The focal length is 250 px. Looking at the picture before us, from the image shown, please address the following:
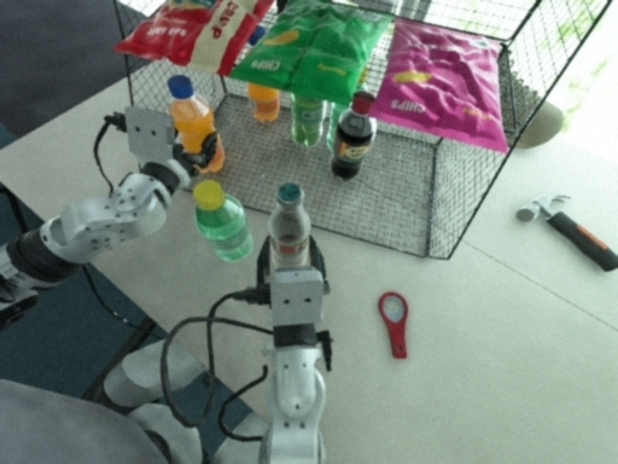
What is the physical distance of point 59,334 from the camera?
41.52 inches

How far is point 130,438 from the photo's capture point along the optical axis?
0.25 m

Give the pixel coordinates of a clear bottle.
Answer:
(292,227)

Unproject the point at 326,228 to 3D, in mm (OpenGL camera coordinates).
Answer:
(31, 5, -451)

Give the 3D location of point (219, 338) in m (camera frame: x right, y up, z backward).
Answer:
(-0.131, -0.155, -0.368)

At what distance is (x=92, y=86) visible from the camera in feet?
2.81

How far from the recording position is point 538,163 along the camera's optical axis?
564mm

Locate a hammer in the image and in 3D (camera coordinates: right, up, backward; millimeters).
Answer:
(555, 218), at (459, 26, -471)

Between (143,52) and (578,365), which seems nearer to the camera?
(143,52)

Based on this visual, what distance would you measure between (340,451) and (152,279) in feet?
1.18

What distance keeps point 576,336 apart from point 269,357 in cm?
48.1

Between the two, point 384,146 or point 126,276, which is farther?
point 384,146

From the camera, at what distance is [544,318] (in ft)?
1.35

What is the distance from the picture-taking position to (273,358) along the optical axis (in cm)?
25.3

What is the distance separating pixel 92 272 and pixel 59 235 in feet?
3.74

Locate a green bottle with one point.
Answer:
(232, 243)

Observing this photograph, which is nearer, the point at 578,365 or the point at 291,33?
the point at 291,33

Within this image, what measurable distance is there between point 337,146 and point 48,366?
1397 millimetres

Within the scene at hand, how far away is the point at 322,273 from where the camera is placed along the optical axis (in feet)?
1.05

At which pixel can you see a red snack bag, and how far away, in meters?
(203, 35), 0.301 meters

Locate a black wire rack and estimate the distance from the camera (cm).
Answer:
[427, 253], 44.2 cm

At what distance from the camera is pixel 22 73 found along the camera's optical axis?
0.86 m

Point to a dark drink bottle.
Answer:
(350,134)
